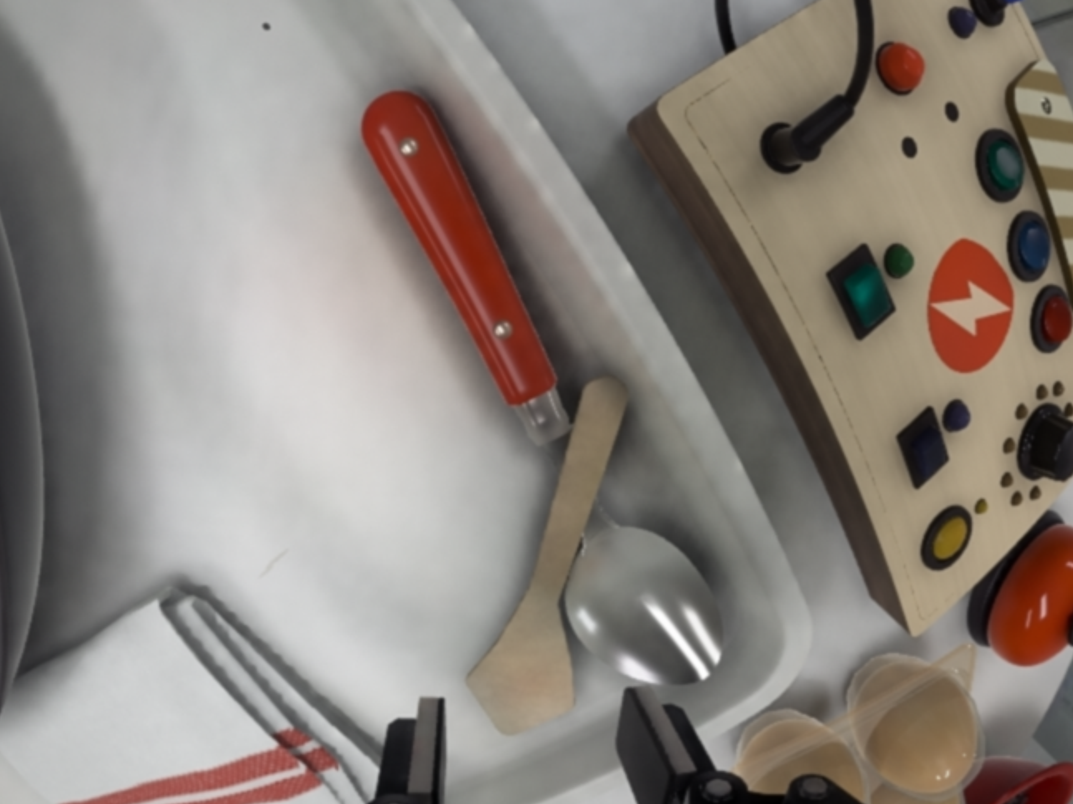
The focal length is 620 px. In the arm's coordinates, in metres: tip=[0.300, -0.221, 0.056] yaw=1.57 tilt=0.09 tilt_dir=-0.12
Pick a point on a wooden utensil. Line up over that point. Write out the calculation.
Wooden utensil: pixel (519, 692)
Going straight down, the gripper lands at: (520, 634)
Offset right in the picture ≈ 0.001 m
Offset up in the picture ≈ -0.025 m
Picture right, in the arm's axes = (cos(yaw), sin(yaw)) = (cos(1.57), sin(1.57)) = (0.001, 1.000)
Picture up, in the arm's axes = (-sin(yaw), cos(yaw)) = (-1.000, 0.001)
Move = offset right * picture right + offset up * picture up = 0.001 * (0.001, 1.000) + (-0.025) * (-1.000, 0.001) = (0.025, 0.001) m
New position = tip + move = (0.300, -0.221) + (0.025, 0.001) = (0.325, -0.220) m
Length of the move = sqrt(0.025^2 + 0.001^2) = 0.025 m
Lined up already (within 0.02 m)? 0.025 >= 0.02, so no
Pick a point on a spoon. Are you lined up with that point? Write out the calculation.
Spoon: pixel (417, 166)
Going straight down, the gripper lands at: (520, 634)
Offset right in the picture ≈ -0.028 m
Offset up in the picture ≈ 0.133 m
Picture right, in the arm's axes = (cos(yaw), sin(yaw)) = (cos(1.57), sin(1.57)) = (0.001, 1.000)
Picture up, in the arm's axes = (-sin(yaw), cos(yaw)) = (-1.000, 0.001)
Move = offset right * picture right + offset up * picture up = -0.028 * (0.001, 1.000) + 0.133 * (-1.000, 0.001) = (-0.133, -0.028) m
New position = tip + move = (0.300, -0.221) + (-0.133, -0.028) = (0.167, -0.249) m
Length of the move = sqrt((-0.133)^2 + (-0.028)^2) = 0.136 m
Lined up (within 0.02 m)? 0.136 >= 0.02, so no
